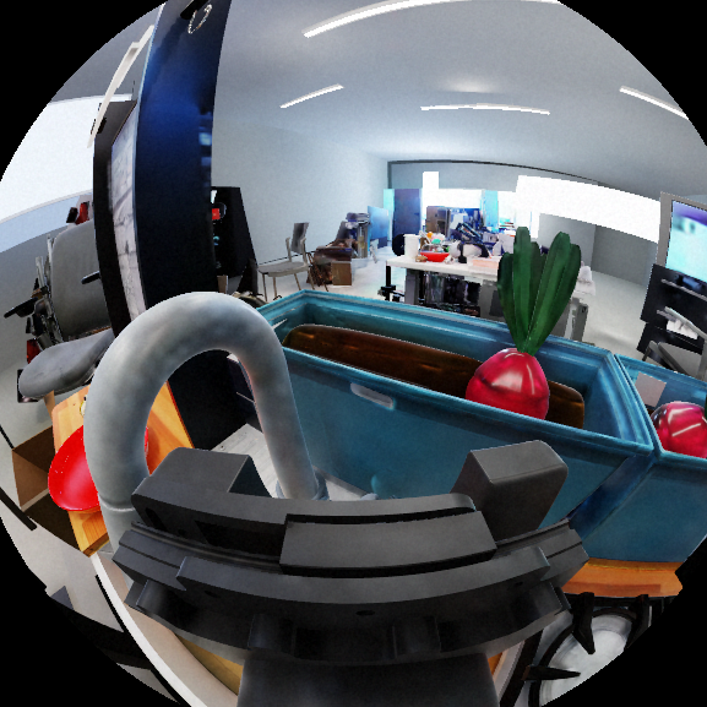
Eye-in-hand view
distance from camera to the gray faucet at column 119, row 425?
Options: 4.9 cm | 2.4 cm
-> 4.9 cm
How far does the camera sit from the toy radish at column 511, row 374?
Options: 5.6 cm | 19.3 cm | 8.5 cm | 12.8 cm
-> 12.8 cm
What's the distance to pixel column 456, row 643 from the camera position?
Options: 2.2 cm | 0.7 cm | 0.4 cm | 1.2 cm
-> 2.2 cm
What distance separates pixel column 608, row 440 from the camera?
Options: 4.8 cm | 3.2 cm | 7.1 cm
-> 7.1 cm
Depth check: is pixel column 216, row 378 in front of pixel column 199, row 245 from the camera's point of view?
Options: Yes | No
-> No
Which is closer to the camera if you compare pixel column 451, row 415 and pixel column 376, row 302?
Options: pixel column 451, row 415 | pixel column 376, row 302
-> pixel column 451, row 415
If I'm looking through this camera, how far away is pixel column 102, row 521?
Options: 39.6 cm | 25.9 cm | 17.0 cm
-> 17.0 cm
